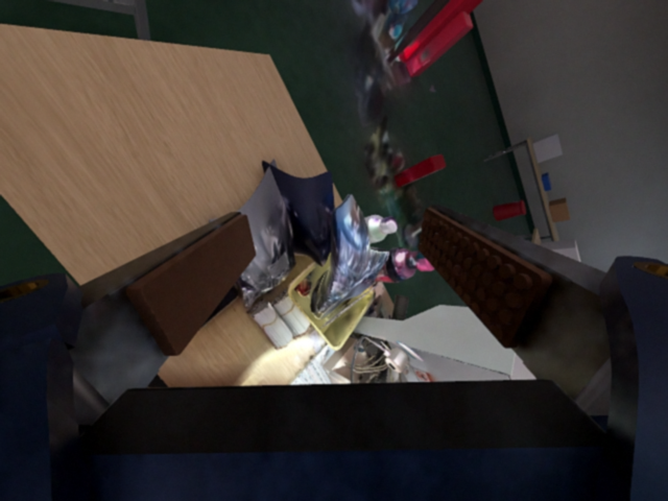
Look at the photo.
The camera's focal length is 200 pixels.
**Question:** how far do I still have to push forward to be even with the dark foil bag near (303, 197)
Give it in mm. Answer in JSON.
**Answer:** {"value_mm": 378}

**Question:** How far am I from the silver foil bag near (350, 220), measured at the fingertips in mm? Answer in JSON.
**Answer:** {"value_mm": 352}

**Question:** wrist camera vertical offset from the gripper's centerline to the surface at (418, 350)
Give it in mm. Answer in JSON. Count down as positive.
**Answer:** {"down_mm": 319}

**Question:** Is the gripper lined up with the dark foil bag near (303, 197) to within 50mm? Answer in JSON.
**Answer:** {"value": false}

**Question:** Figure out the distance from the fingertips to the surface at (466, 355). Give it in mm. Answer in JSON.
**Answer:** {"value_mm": 379}

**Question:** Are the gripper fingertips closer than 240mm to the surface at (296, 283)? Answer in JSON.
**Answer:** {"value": false}

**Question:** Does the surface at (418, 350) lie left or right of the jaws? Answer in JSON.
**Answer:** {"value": "right"}

